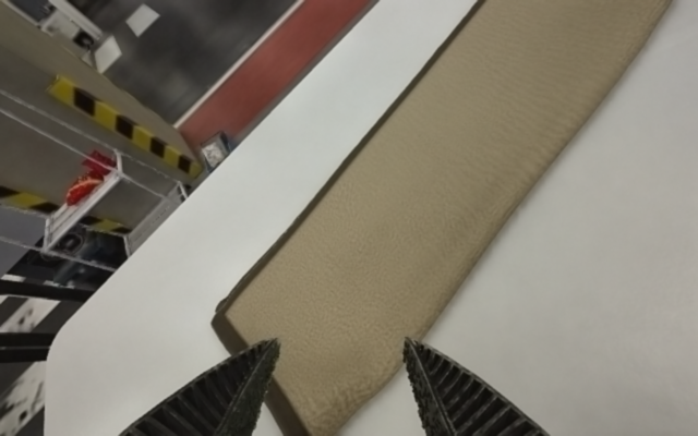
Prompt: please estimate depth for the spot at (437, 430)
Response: The camera is 3.1 inches from the spot at (437, 430).

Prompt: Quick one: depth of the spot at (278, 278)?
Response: It's about 10.0 inches away.

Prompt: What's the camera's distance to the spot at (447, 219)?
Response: Roughly 8.3 inches.

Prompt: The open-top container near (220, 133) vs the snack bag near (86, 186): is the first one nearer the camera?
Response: no

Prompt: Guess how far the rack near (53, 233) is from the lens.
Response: The rack near (53, 233) sits about 52.6 inches away.

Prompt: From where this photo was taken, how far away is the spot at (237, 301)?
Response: About 10.3 inches.

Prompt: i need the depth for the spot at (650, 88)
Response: 7.7 inches or so.

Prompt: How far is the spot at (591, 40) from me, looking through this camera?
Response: I'd say 8.8 inches.

